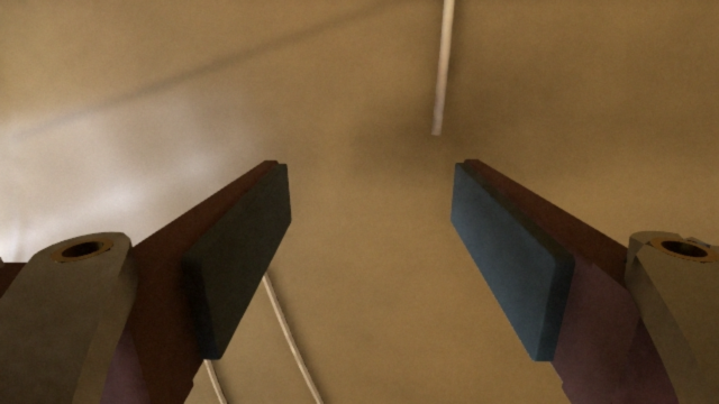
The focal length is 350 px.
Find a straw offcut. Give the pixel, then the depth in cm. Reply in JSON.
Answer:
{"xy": [446, 51], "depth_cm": 11.4}

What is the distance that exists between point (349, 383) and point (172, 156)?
136 millimetres

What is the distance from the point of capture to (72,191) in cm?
15.8

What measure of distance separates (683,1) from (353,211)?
0.125m

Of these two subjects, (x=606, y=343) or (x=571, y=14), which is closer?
(x=606, y=343)

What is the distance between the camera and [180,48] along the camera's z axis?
13.0cm

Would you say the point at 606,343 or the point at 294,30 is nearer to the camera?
the point at 606,343

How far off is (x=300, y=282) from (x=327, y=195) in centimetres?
4.5

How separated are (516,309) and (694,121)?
108mm

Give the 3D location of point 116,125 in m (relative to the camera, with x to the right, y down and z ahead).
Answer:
(-0.101, -0.032, 0.144)

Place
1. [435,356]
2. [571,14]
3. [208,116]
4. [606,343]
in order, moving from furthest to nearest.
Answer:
[435,356]
[208,116]
[571,14]
[606,343]

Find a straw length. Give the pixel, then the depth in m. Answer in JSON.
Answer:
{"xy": [311, 384], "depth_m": 0.173}

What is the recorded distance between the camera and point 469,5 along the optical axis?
0.112 metres

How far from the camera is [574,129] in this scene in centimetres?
12.0

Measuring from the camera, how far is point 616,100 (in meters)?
0.115

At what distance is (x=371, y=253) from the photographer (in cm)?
14.7

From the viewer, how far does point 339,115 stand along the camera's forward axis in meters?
0.130

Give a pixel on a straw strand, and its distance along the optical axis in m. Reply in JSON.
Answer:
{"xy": [212, 373], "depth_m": 0.181}

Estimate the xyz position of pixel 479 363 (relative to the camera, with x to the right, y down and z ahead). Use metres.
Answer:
(0.055, 0.074, 0.159)

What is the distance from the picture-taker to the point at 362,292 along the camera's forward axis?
155mm
